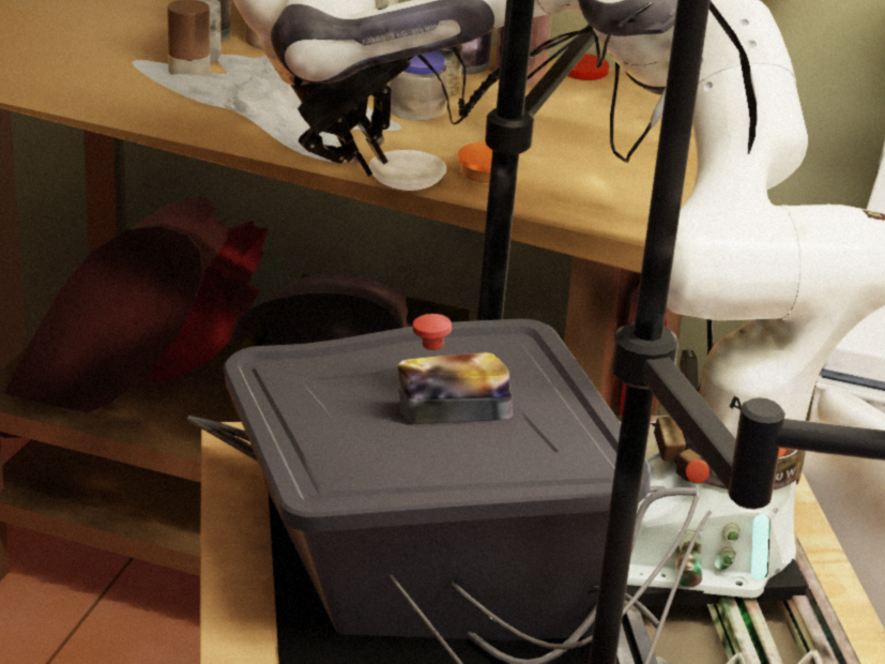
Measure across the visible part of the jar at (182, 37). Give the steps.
Actual size ≈ 5.8 cm
Edges: (168, 37), (209, 37)
Apparent size = 209 − 168 = 41 px
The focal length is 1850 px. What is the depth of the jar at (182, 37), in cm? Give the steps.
Depth = focal length × actual size / apparent size = 1850 × 5.8 / 41 = 261.7 cm
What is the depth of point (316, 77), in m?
2.09
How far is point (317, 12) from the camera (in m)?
2.06
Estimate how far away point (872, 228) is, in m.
1.79
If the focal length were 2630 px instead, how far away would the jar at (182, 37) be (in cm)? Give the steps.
Depth = focal length × actual size / apparent size = 2630 × 5.8 / 41 = 372.0 cm
